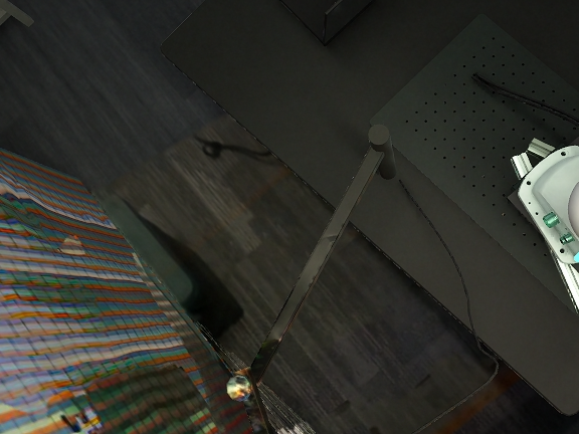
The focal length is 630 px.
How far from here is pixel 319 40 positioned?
128.3 cm

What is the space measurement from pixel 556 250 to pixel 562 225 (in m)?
0.06

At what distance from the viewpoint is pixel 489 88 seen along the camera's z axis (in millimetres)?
1170

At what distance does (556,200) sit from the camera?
1046mm

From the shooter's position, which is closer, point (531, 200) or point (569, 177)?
point (569, 177)

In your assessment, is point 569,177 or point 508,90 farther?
point 508,90

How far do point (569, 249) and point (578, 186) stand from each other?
347 millimetres

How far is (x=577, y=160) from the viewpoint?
105.9 centimetres

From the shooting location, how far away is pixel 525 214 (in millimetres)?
1128

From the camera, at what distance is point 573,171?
1047 millimetres

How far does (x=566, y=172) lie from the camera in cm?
105.3

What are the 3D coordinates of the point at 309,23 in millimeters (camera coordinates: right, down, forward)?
(41, -394, 1285)

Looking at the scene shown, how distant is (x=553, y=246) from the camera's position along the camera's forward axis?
1.10 m

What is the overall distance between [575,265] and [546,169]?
0.583 feet

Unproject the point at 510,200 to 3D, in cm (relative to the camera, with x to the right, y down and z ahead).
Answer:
(40.1, -3.0, 113.7)

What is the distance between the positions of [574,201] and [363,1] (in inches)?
24.02

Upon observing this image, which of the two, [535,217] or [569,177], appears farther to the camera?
[535,217]

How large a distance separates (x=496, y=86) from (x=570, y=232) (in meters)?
0.31

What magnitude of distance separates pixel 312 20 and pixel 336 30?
0.07m

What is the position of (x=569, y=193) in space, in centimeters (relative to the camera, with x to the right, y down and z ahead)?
(46.1, -3.9, 103.0)

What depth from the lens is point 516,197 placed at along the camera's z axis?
1135mm
